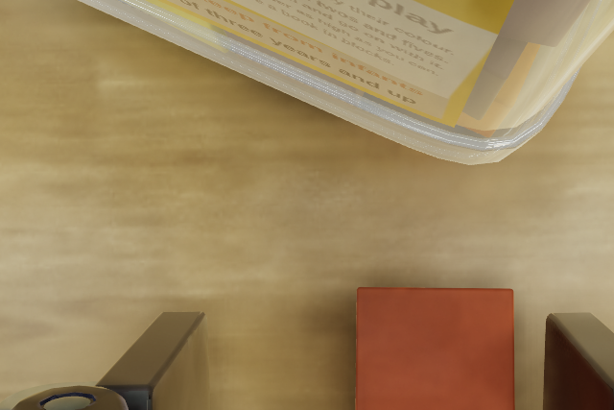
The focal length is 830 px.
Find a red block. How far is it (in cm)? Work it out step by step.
Pixel: (439, 369)
Edge pixels: (356, 367), (514, 369)
Span in the image = sqrt((514 - 356)^2 + (369 - 367)^2) = 158 px
Actual span: about 2.5 cm
Depth = focal length * actual span / span in the image = 830 * 2.5 / 158 = 13.1 cm
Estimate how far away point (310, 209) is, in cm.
16.1
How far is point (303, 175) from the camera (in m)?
0.16
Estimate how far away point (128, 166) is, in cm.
16.2
